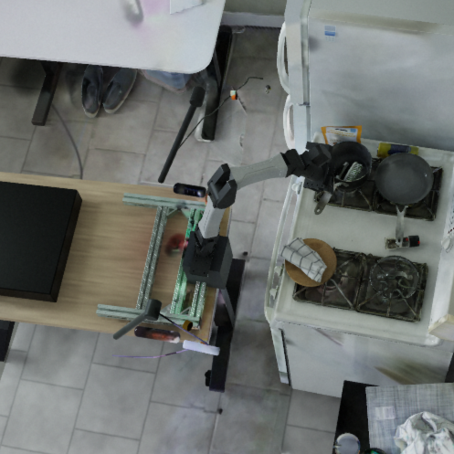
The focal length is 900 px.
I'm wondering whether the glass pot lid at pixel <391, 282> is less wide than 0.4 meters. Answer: Yes
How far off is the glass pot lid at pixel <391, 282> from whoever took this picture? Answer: ~3.05 meters
